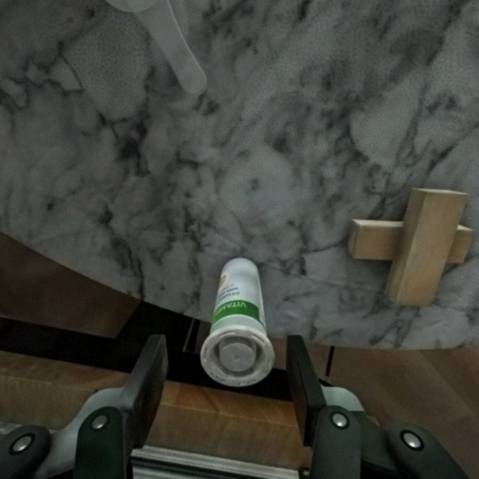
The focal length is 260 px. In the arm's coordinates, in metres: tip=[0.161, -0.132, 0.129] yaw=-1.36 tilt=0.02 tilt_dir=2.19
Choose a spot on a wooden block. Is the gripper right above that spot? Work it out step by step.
Wooden block: pixel (404, 285)
Going straight down, the gripper lands at: (233, 274)
Gap right in the picture ≈ 0.112 m
Gap up in the picture ≈ 0.009 m (measured in the arm's xy plane; from this camera angle, the point appears below the landing spot)
Picture right, in the arm's axes = (cos(yaw), sin(yaw)) = (cos(-1.36), sin(-1.36)) = (0.209, -0.978)
Picture up, in the arm's axes = (-sin(yaw), cos(yaw)) = (0.978, 0.209)
Move = gap right * picture right + gap up * picture up = 0.112 * (0.209, -0.978) + 0.009 * (0.978, 0.209) = (0.032, -0.108) m
Goal = tip + move = (0.161, -0.132) + (0.032, -0.108) = (0.193, -0.240) m
Distance to move = sqrt(0.032^2 + (-0.108)^2) = 0.113 m
Lined up (within 0.02 m)? 0.113 >= 0.02, so no
